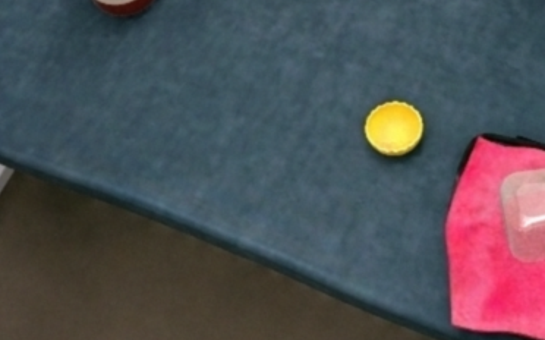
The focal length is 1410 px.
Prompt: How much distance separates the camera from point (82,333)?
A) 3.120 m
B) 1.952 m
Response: B) 1.952 m

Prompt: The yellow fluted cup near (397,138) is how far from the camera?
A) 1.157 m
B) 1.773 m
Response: A) 1.157 m

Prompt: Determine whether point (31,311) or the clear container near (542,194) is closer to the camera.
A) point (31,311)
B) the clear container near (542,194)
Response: B) the clear container near (542,194)

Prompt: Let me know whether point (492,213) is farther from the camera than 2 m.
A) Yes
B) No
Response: B) No

